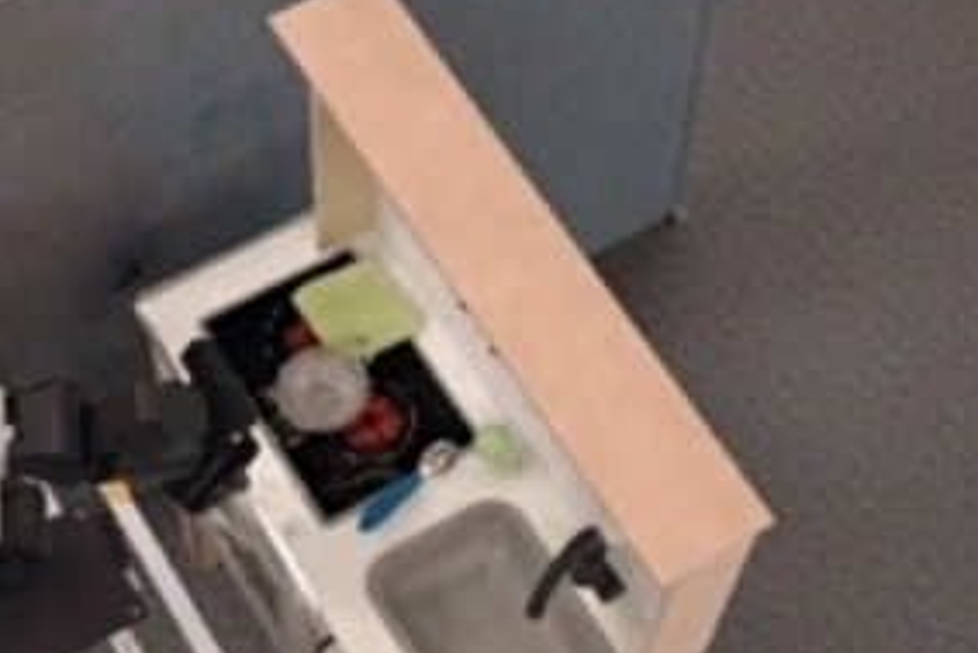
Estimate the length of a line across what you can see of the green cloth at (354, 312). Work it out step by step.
Real size ≈ 9.2 cm
Endpoints: (318, 335), (390, 290)
Apparent size = sqrt((390 - 318)^2 + (335 - 290)^2) = 85 px
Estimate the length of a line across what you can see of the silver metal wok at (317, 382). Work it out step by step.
Real size ≈ 8.6 cm
Endpoints: (304, 349), (334, 427)
Apparent size = sqrt((334 - 304)^2 + (427 - 349)^2) = 84 px
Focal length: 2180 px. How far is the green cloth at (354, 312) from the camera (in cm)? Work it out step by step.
Depth = focal length * real size / apparent size = 2180 * 9.2 / 85 = 236.0 cm
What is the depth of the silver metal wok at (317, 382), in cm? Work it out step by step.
Depth = focal length * real size / apparent size = 2180 * 8.6 / 84 = 223.2 cm
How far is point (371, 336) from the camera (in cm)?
226.0
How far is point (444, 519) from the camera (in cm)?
217.3
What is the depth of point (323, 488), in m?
2.18
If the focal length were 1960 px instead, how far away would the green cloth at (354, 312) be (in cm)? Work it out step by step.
Depth = focal length * real size / apparent size = 1960 * 9.2 / 85 = 212.1 cm
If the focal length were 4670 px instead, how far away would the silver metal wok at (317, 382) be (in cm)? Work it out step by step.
Depth = focal length * real size / apparent size = 4670 * 8.6 / 84 = 478.1 cm
